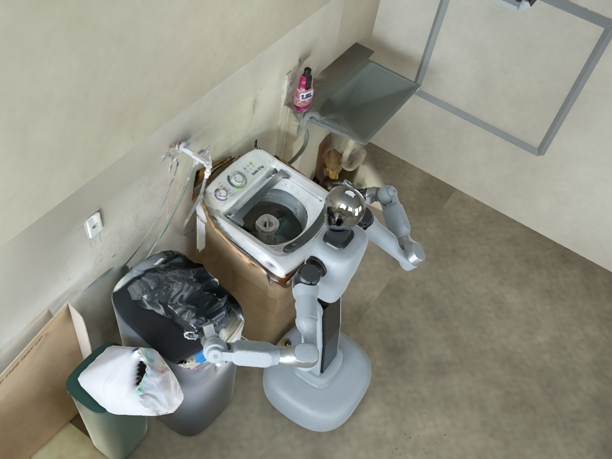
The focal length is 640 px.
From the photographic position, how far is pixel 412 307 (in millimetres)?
4223

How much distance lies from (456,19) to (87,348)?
2975mm

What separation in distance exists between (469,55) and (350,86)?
83.3 centimetres

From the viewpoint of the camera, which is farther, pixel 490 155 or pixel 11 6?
pixel 490 155

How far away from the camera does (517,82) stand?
4143mm

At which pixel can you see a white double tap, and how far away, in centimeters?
(180, 147), 302.4 centimeters

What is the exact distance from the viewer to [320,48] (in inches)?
153.38

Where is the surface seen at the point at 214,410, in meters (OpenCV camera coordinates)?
(-0.495, 0.976, 3.452)

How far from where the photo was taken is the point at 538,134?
4.292 metres

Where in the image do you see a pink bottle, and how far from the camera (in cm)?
[306,85], 366.9 cm

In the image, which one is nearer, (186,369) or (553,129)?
(186,369)

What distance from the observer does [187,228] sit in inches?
141.72

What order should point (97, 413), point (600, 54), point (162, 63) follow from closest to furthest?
1. point (162, 63)
2. point (97, 413)
3. point (600, 54)

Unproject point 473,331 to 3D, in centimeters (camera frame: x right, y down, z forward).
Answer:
(108.8, 66.4, 416.6)

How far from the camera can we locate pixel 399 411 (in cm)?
374.7

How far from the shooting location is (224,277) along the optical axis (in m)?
3.543

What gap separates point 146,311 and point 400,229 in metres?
1.260

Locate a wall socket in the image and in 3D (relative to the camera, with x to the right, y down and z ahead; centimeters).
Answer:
[95, 220], at (-90.7, -3.7, 275.2)

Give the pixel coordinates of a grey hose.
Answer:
(183, 190)

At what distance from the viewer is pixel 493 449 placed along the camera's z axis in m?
3.673

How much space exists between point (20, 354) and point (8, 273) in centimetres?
42.2
